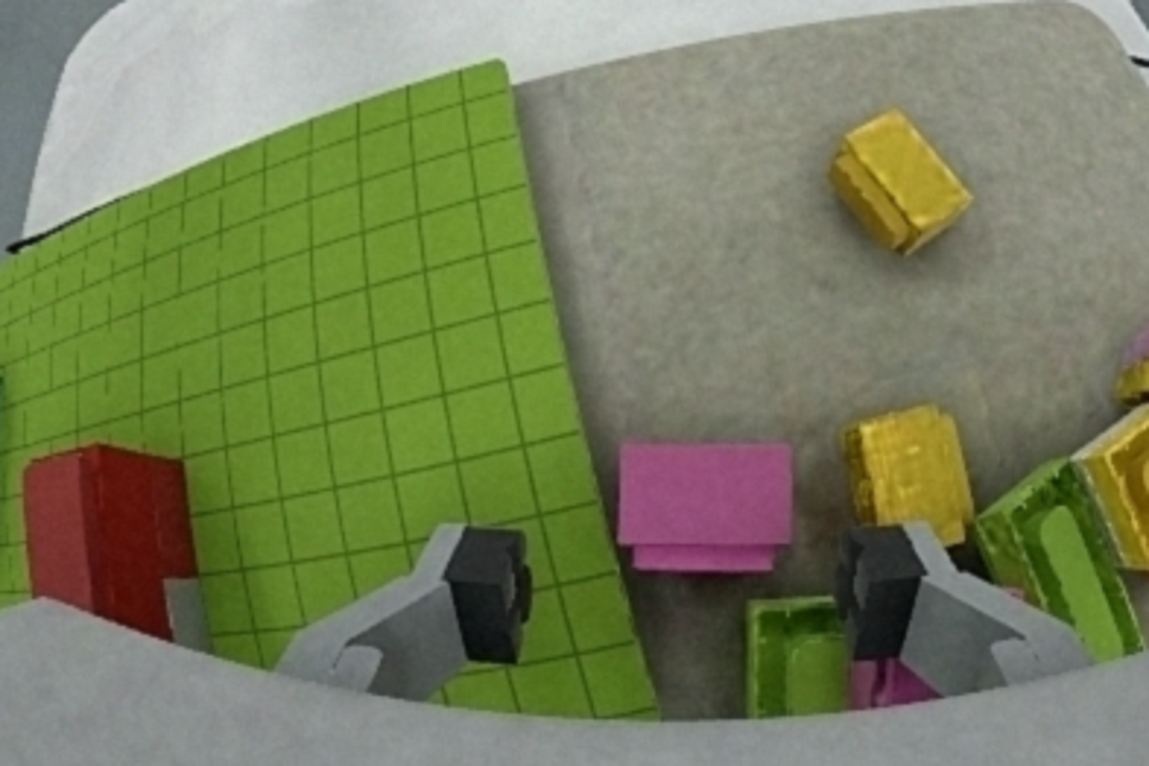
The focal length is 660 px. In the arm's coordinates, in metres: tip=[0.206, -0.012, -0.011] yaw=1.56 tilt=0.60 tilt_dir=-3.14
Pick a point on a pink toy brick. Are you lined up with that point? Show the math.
Pink toy brick: at (673, 486)
Going straight down, the gripper lands at: (683, 556)
Error right in the picture ≈ -0.001 m
Error up in the picture ≈ 0.013 m
Picture right, in the arm's axes = (cos(yaw), sin(yaw)) = (cos(1.56), sin(1.56)) = (0.011, 1.000)
Picture up, in the arm's axes = (-sin(yaw), cos(yaw)) = (-1.000, 0.011)
Move = error right × picture right + error up × picture up = -0.001 × (0.011, 1.000) + 0.013 × (-1.000, 0.011) = (-0.013, -0.001) m
Target = tip + move = (0.206, -0.012) + (-0.013, -0.001) = (0.193, -0.013) m
Length of the move = √((-0.013)² + (-0.001)²) = 0.013 m
Lined up (within 0.02 m)? 0.013 < 0.02, so yes
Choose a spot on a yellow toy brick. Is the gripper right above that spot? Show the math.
Yellow toy brick: at (890, 150)
Going straight down, the gripper lands at: (683, 556)
Error right in the picture ≈ 0.054 m
Error up in the picture ≈ 0.095 m
Picture right, in the arm's axes = (cos(yaw), sin(yaw)) = (cos(1.56), sin(1.56)) = (0.011, 1.000)
Picture up, in the arm's axes = (-sin(yaw), cos(yaw)) = (-1.000, 0.011)
Move = error right × picture right + error up × picture up = 0.054 × (0.011, 1.000) + 0.095 × (-1.000, 0.011) = (-0.094, 0.055) m
Target = tip + move = (0.206, -0.012) + (-0.094, 0.055) = (0.112, 0.043) m
Length of the move = √((-0.094)² + 0.055²) = 0.109 m
Lined up (within 0.02 m)? 0.109 ≥ 0.02, so no
